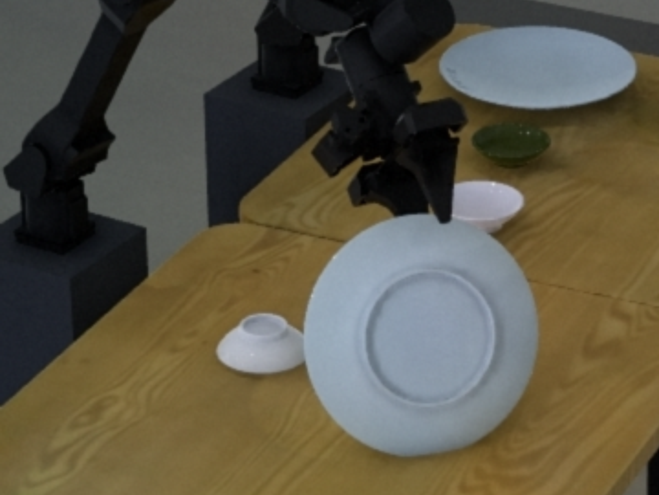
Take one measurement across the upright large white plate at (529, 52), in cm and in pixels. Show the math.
Physical size ≈ 23.2 cm
Edges: (439, 67), (636, 67)
Size in pixels = 636 − 439 = 197 px
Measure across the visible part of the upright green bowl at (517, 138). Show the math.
Physical size ≈ 8.6 cm
Edges: (472, 145), (548, 145)
Size in pixels = 548 − 472 = 76 px
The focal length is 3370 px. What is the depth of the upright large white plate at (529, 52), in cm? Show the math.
Distance from the camera = focal length × physical size ÷ size in pixels = 3370 × 23.2 ÷ 197 = 396.9 cm
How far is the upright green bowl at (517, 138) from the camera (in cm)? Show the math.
Distance from the camera = focal length × physical size ÷ size in pixels = 3370 × 8.6 ÷ 76 = 381.3 cm
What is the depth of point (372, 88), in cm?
318.0
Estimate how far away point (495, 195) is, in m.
3.673
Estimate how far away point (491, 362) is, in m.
3.218
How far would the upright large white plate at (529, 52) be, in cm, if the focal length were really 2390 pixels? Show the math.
Distance from the camera = focal length × physical size ÷ size in pixels = 2390 × 23.2 ÷ 197 = 281.5 cm
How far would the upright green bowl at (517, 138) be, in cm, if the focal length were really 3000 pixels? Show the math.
Distance from the camera = focal length × physical size ÷ size in pixels = 3000 × 8.6 ÷ 76 = 339.5 cm
